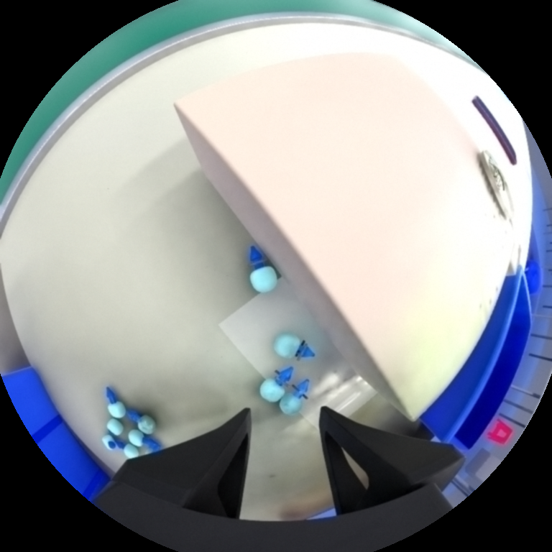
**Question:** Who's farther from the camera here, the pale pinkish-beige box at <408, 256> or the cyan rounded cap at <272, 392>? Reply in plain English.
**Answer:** It's the cyan rounded cap.

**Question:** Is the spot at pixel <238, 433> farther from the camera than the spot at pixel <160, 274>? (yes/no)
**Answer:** No

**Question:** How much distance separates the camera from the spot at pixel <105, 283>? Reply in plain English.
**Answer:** Approximately 9.4 cm.

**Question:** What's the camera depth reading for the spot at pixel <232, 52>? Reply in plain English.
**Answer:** Roughly 10.2 cm.

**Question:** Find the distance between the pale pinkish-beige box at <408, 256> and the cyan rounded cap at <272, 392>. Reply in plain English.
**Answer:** roughly 9.0 cm

